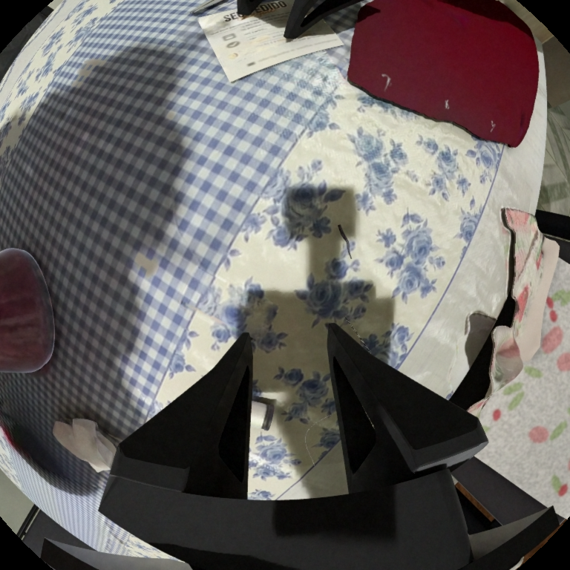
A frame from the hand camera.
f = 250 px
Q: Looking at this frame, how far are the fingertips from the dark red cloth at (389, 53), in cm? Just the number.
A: 22.4
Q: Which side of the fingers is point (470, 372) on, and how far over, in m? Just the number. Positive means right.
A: 0.214
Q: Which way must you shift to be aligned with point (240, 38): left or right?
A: left
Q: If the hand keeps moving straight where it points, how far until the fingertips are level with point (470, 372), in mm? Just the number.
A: 50
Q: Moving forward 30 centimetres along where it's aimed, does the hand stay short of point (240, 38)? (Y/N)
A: N
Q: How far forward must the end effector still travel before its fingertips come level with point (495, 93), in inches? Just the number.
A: 4.5
